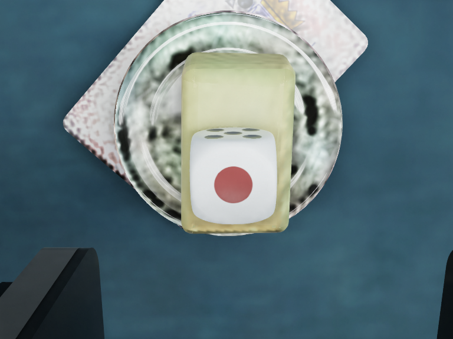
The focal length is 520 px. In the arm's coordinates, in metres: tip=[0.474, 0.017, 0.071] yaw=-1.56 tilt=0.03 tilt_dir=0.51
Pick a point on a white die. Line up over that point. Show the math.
White die: at (225, 193)
Going straight down, the gripper lands at: (258, 210)
Gap right in the picture ≈ -0.008 m
Gap up in the picture ≈ 0.009 m
Picture right, in the arm's axes = (cos(yaw), sin(yaw)) = (cos(-1.56), sin(-1.56)) = (0.011, -1.000)
Picture up, in the arm's axes = (-sin(yaw), cos(yaw)) = (1.000, 0.011)
Move = gap right × picture right + gap up × picture up = -0.008 × (0.011, -1.000) + 0.009 × (1.000, 0.011) = (0.009, 0.008) m
Goal = tip + move = (0.474, 0.017) + (0.009, 0.008) = (0.483, 0.025) m
Distance to move = √(0.009² + 0.008²) = 0.012 m
Lined up before moving (within 0.02 m)? 0.012 < 0.02, so yes
